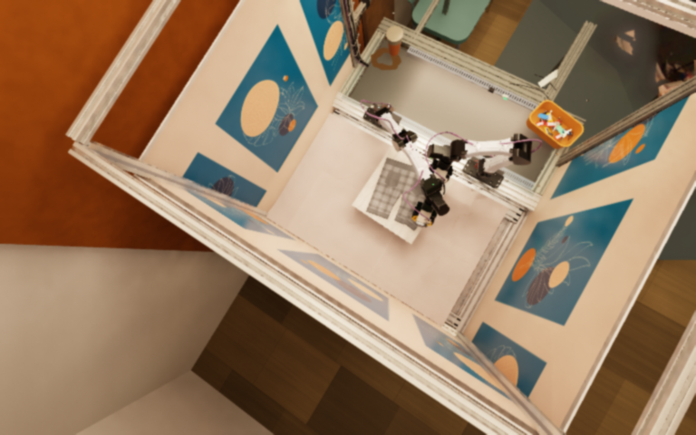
Query: Using depth, how far is the orange tray at column 547, row 118 from the board at column 401, row 233? Round it.
Result: about 1.0 meters
Query: Find the difference in distance from the camera, the orange tray at column 547, row 118 versus the spot at pixel column 50, row 228. Round it.
Result: about 0.7 meters
Query: How far does the camera sit from the board at column 401, row 233? Round it.
Result: about 1.6 meters
